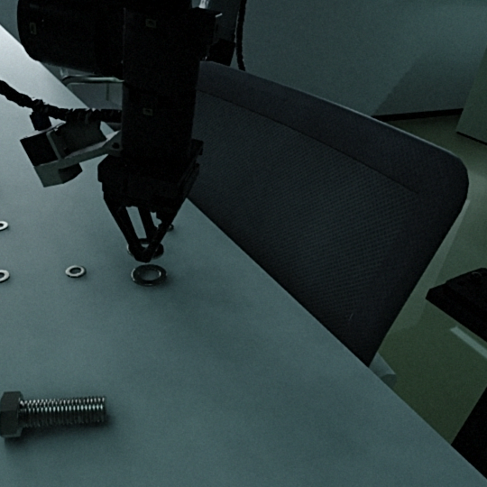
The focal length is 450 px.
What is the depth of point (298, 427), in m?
0.324
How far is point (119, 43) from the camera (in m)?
0.342
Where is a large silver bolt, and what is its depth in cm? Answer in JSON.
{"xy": [85, 408], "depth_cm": 30.3}
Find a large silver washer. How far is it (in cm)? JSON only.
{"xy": [141, 268], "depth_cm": 46.4}
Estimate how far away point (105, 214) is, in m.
0.557
